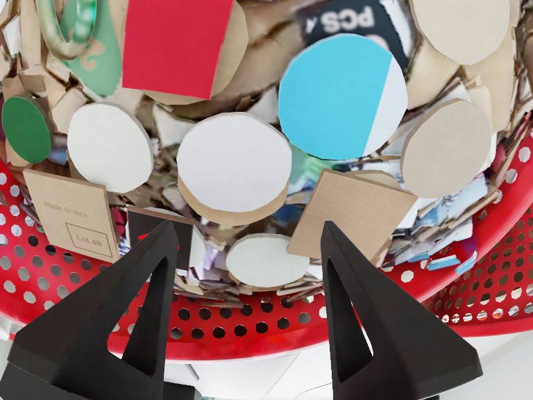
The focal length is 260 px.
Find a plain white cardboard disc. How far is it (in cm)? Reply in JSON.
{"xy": [231, 144], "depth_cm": 11.3}
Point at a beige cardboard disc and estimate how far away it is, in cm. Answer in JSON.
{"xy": [451, 151], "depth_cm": 10.5}
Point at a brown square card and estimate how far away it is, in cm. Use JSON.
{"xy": [72, 205], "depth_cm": 14.0}
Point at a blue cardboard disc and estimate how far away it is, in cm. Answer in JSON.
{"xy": [323, 103], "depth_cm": 9.9}
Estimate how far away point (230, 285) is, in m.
0.207
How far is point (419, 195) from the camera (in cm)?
12.3
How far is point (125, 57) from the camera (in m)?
0.088
